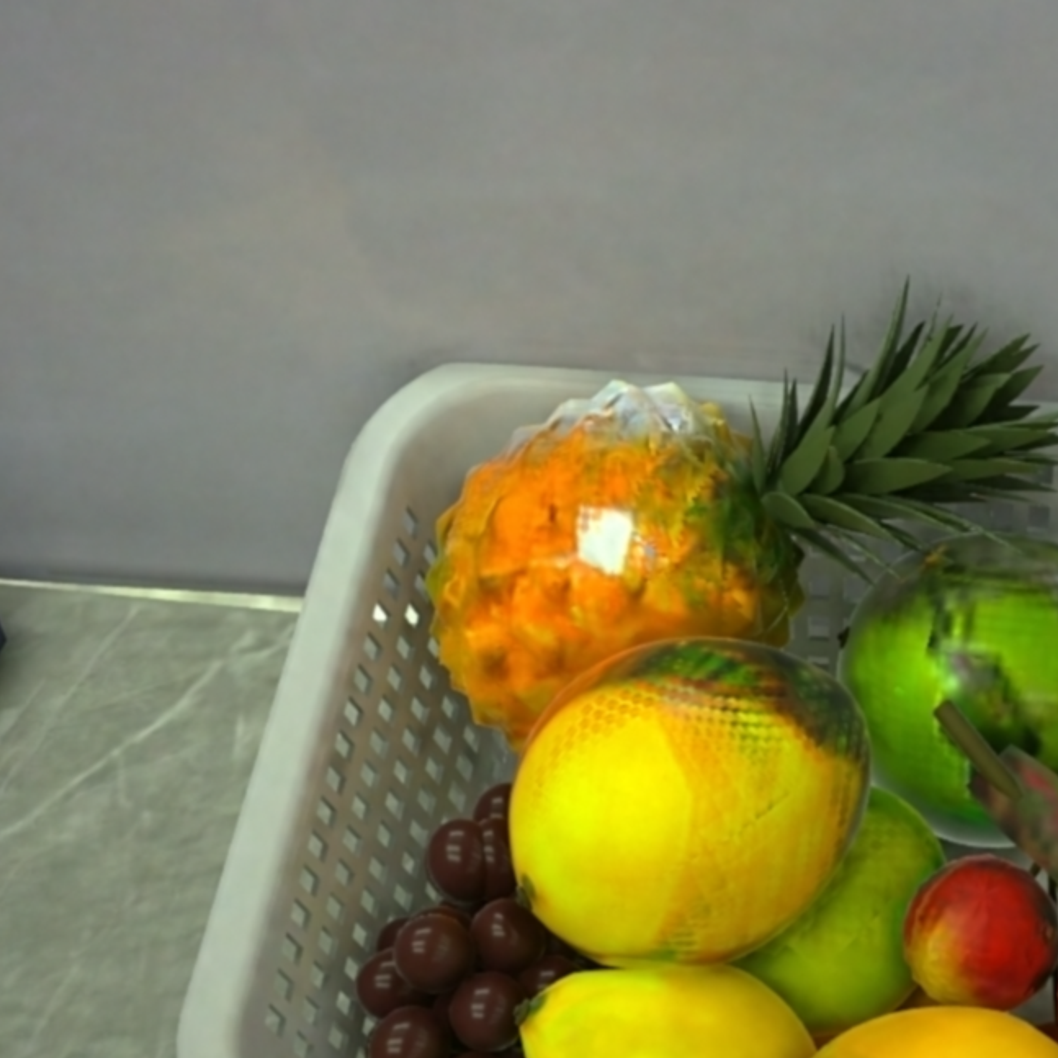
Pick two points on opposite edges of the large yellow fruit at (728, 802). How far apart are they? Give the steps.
Actual size ~ 9.0 cm
Opposite edges: (510, 802), (867, 802)
Size in pixels = 867 - 510 = 357 px
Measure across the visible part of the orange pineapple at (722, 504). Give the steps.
Actual size ~ 17.3 cm
Opposite edges: (433, 620), (1031, 382)
Size in pixels = sqrt((1031 - 433)**2 + (620 - 382)**2) = 644 px
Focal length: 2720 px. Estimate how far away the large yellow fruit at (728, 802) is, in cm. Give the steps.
Distance from the camera = focal length * actual size / size in pixels = 2720 * 9.0 / 357 = 68.6 cm
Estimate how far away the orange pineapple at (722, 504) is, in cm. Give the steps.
Distance from the camera = focal length * actual size / size in pixels = 2720 * 17.3 / 644 = 73.1 cm
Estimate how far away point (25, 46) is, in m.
0.707
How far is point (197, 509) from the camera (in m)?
0.851
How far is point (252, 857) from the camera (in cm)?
68.2
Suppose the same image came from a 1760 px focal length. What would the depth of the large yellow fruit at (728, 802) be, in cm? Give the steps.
Distance from the camera = focal length * actual size / size in pixels = 1760 * 9.0 / 357 = 44.4 cm
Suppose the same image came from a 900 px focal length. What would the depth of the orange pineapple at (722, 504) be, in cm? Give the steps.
Distance from the camera = focal length * actual size / size in pixels = 900 * 17.3 / 644 = 24.2 cm
